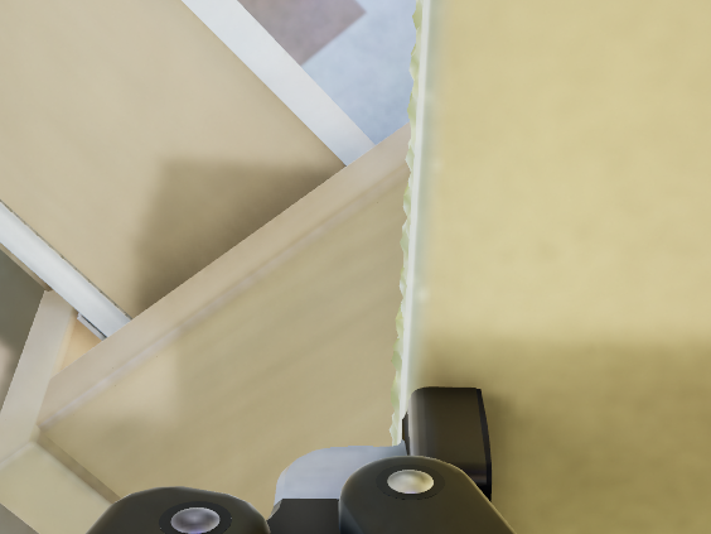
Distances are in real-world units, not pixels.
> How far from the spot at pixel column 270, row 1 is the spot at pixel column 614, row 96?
That's roughly 6.3 in.
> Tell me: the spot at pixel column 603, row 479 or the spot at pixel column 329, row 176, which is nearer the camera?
The closer one is the spot at pixel column 603, row 479.
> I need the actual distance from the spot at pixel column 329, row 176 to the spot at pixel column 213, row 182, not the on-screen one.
Around 1.0 in, point to point.
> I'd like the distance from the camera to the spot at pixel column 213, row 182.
Estimated at 12.1 in.
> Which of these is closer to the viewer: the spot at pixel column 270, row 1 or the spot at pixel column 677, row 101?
The closer one is the spot at pixel column 677, row 101.
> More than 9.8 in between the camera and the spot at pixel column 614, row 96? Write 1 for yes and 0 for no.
0
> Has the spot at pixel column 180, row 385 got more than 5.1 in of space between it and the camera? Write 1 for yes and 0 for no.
1
